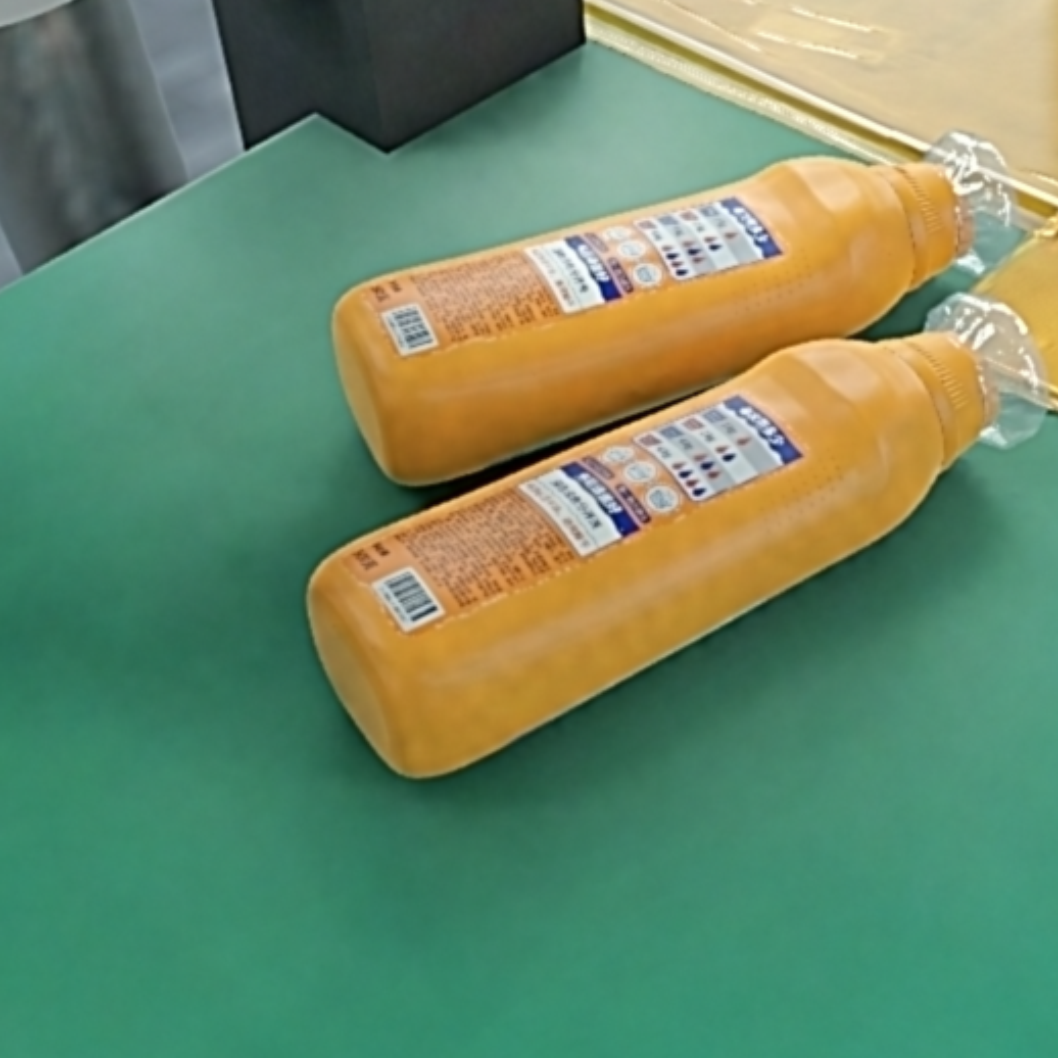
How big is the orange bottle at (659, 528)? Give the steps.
Real size ≈ 27.3 cm
Opposite edges: (335, 691), (977, 369)
Size in the image = √((977 − 335)² + (691 − 369)²) = 718 px
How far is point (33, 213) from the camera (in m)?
1.121
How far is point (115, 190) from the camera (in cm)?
112.0
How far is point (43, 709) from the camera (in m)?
0.713
